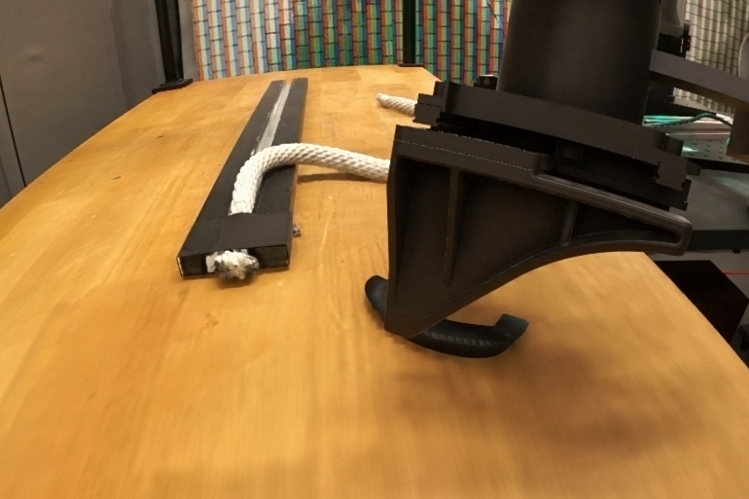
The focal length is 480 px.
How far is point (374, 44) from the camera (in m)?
1.200
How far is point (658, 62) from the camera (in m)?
0.130
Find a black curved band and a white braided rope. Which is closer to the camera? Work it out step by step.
Black curved band: pixel (457, 333), depth ≈ 21.4 cm
White braided rope: pixel (245, 185), depth ≈ 32.9 cm
Depths: 21.4 < 32.9
Answer: black curved band
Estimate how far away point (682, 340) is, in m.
0.224
